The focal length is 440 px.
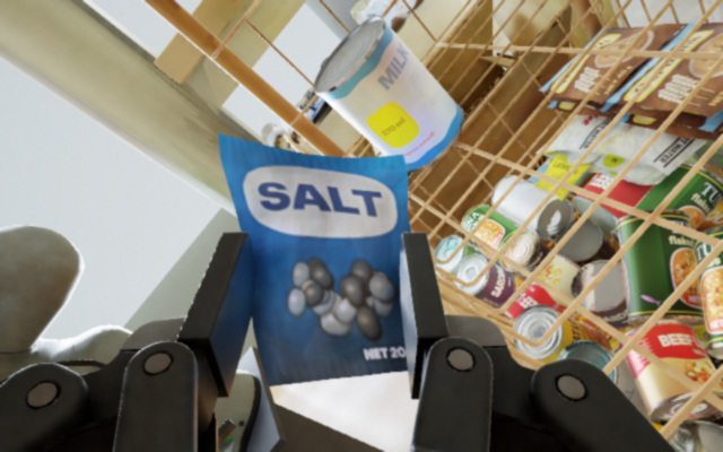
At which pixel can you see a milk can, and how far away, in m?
(395, 96), 0.318 m

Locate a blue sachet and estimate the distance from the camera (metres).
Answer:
[315,207], 0.133 metres

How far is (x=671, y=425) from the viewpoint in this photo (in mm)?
158

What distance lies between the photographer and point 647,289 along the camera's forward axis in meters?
0.346

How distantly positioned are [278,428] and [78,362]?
10.89 inches

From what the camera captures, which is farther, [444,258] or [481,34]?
[481,34]

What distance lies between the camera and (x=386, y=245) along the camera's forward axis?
0.427 feet

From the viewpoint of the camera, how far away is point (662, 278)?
34.1 centimetres

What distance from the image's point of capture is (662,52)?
255mm

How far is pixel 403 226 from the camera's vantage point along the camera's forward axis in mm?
137

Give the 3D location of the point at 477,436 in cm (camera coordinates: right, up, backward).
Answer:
(1.8, -3.3, -6.9)

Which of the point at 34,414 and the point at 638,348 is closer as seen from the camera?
the point at 34,414

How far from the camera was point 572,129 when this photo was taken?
1.651 feet

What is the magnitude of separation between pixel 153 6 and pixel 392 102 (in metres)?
0.240

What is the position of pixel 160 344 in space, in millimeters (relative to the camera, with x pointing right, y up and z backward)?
(-38, -22, -83)

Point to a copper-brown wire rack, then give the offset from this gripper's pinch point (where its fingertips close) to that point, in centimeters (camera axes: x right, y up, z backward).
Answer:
(584, 10), offset (28.2, 27.1, -41.0)

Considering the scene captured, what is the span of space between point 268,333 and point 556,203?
0.461 m

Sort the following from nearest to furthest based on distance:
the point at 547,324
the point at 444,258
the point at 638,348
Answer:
the point at 638,348 → the point at 547,324 → the point at 444,258

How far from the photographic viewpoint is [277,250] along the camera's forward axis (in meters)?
0.129

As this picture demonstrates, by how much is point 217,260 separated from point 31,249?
1.639 ft
